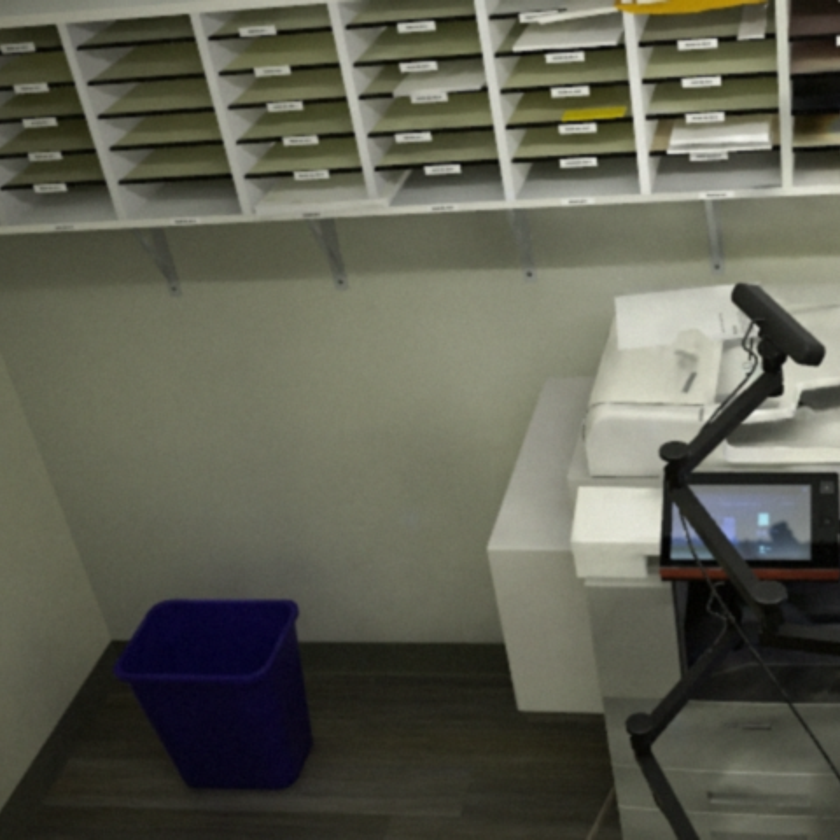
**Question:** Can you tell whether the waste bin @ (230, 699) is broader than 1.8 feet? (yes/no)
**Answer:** no

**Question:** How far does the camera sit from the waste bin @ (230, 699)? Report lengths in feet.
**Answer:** 10.1 feet

